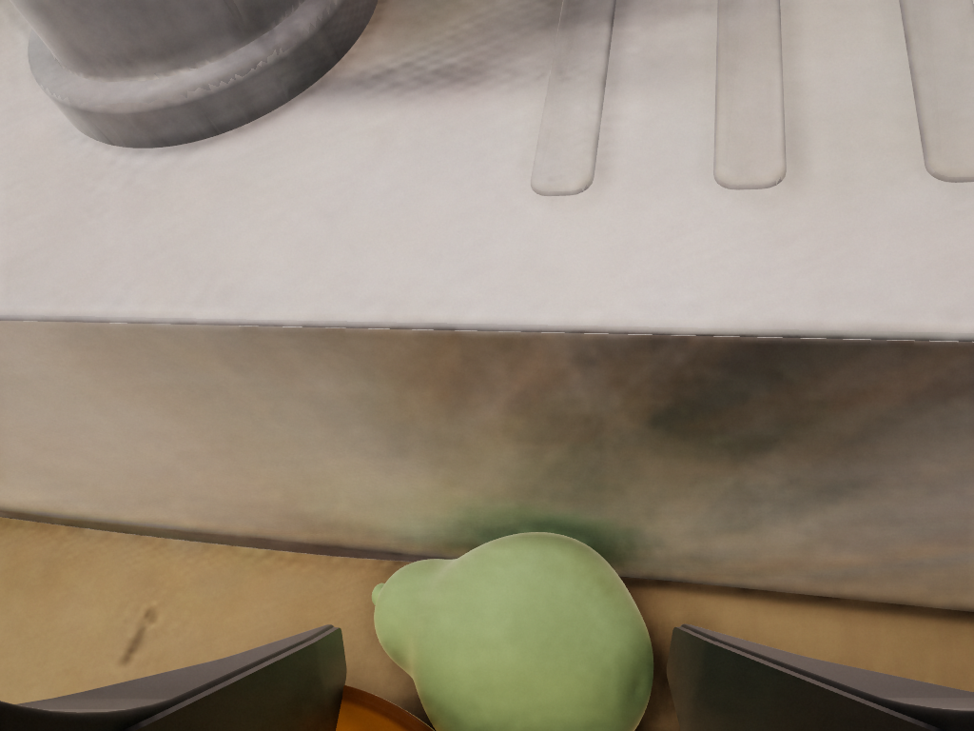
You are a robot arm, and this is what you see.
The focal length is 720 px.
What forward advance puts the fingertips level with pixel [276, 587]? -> 35 millimetres
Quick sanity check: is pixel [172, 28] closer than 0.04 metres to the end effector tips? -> No
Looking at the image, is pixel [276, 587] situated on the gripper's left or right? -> Left
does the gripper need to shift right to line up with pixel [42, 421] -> No
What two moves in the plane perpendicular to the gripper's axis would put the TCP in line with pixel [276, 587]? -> 52 millimetres to the left / 22 millimetres down
